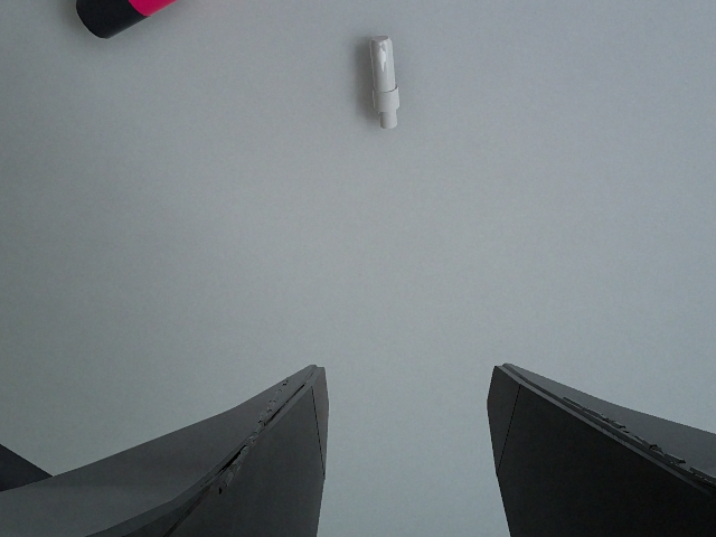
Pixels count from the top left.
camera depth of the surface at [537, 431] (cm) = 7.5
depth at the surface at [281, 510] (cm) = 6.5
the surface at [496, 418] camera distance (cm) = 10.0
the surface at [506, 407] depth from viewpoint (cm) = 9.1
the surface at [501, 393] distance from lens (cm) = 9.5
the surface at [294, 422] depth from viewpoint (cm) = 7.2
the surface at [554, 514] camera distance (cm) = 7.0
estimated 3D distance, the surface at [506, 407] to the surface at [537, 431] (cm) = 1.6
